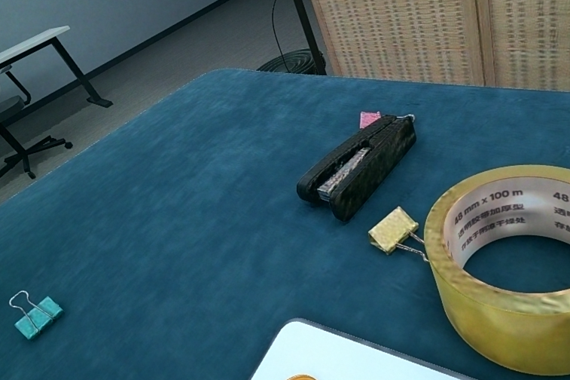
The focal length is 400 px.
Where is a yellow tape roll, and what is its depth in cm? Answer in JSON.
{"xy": [524, 341], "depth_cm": 18.0}
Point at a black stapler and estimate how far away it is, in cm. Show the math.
Pixel: (345, 172)
Edges: (340, 144), (383, 181)
Span in the image = sqrt((383 - 340)^2 + (181 - 144)^2) = 57 px
True span: about 5.3 cm
Depth = focal length * true span / span in the image = 400 * 5.3 / 57 = 37.2 cm
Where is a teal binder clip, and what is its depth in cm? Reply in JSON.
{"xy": [47, 310], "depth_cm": 35.6}
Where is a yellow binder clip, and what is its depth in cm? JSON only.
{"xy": [385, 240], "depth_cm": 28.5}
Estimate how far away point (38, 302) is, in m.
0.39
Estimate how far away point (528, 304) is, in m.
0.17
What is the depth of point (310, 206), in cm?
35.6
